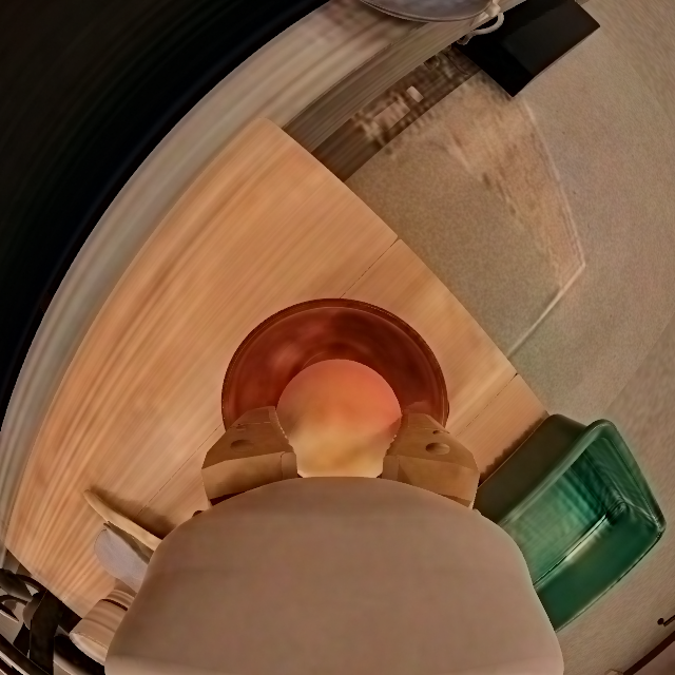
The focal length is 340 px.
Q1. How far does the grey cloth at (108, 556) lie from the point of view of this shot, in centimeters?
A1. 30

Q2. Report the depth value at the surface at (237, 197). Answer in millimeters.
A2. 241

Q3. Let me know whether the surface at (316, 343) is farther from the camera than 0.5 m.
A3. No.

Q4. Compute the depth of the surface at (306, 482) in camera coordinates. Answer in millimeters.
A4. 82

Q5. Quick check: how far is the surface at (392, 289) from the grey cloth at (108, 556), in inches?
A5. 18

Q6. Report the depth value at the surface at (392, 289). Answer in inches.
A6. 10

